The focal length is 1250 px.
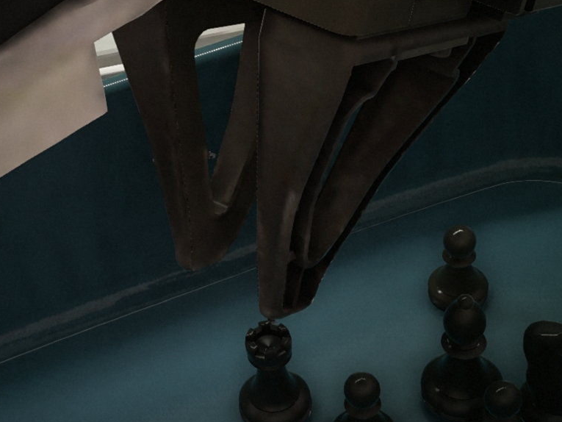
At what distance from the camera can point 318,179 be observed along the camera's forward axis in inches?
9.56

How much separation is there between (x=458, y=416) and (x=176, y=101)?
11.0cm

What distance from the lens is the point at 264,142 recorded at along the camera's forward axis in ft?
0.78

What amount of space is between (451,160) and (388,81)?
103mm

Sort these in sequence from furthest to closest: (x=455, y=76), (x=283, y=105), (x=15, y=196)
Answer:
(x=15, y=196), (x=455, y=76), (x=283, y=105)

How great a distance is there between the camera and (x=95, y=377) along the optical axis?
32.4cm

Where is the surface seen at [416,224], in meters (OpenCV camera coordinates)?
(0.039, 0.004, 0.358)

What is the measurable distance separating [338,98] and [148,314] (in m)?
0.14

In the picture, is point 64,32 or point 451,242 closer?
point 64,32

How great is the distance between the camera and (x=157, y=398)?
31.8 cm

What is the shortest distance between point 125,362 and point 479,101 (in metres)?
0.12

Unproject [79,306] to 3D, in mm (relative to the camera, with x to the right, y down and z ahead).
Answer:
(-55, 26, 338)

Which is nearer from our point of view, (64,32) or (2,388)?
(64,32)

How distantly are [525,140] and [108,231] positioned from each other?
125 millimetres

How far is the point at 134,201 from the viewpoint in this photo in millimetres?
329

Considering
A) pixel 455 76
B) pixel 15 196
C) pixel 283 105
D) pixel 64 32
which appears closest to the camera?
pixel 64 32

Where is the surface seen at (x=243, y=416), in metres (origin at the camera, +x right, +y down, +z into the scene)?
(-0.009, 0.051, 0.310)

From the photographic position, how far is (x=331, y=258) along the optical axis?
0.27m

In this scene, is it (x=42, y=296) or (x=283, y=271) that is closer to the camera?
(x=283, y=271)

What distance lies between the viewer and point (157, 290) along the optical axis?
34.4 cm

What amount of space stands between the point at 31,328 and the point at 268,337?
0.07 m

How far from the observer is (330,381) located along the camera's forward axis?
31.9 centimetres

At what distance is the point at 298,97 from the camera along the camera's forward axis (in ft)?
0.73
